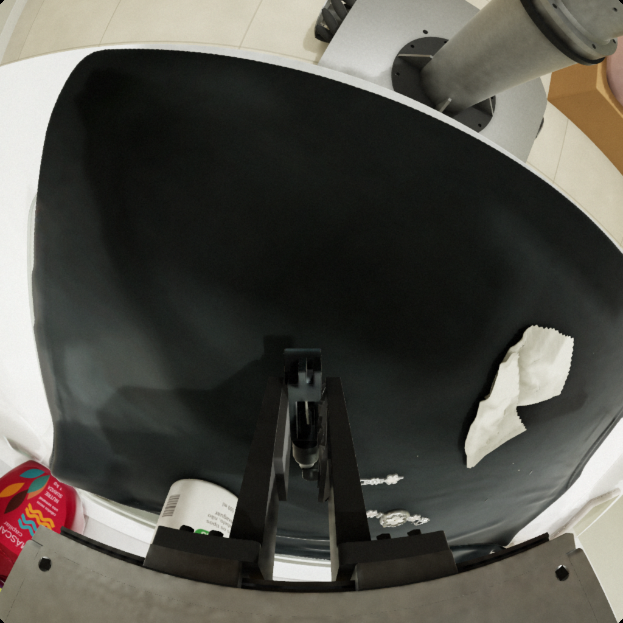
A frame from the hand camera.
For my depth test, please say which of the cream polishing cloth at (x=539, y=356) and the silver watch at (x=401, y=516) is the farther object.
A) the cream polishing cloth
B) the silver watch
B) the silver watch
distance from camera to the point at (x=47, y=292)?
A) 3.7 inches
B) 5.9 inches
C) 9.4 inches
B) 5.9 inches
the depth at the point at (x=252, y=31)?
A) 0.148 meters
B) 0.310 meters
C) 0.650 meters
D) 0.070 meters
C) 0.650 meters
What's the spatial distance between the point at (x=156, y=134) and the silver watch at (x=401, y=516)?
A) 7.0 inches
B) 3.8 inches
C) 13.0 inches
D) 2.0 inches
C) 13.0 inches
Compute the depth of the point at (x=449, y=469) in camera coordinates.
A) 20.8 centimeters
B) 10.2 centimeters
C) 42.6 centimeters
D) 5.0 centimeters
A) 20.8 centimeters
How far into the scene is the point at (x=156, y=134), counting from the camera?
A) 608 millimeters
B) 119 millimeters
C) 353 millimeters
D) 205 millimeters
B) 119 millimeters
